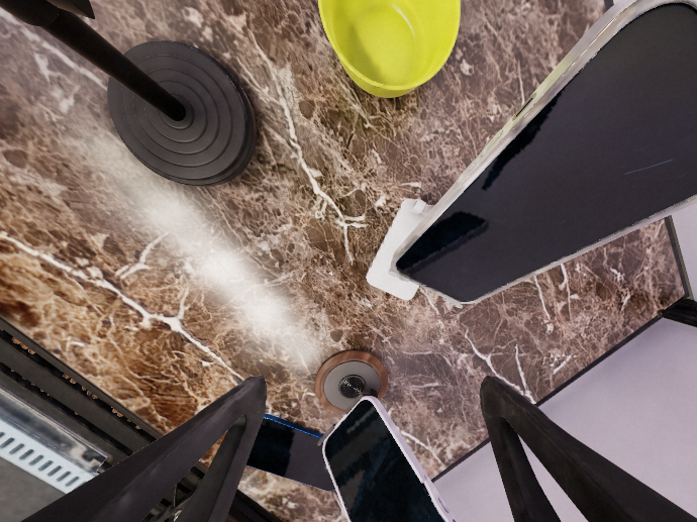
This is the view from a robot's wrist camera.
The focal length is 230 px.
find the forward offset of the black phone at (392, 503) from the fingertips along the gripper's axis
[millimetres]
15 millimetres
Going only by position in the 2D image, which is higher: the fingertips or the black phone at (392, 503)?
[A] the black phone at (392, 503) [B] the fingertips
B
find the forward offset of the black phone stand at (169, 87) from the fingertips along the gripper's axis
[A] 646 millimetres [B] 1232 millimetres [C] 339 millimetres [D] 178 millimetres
D
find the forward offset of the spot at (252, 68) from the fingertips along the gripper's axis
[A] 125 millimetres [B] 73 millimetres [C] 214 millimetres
C
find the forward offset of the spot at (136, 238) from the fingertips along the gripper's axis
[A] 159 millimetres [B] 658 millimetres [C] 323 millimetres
A
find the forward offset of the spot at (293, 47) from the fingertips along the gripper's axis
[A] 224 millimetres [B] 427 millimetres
A
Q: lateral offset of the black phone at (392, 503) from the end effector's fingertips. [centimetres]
right: 1.2 centimetres
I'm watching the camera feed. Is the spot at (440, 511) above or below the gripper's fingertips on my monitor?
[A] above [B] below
B
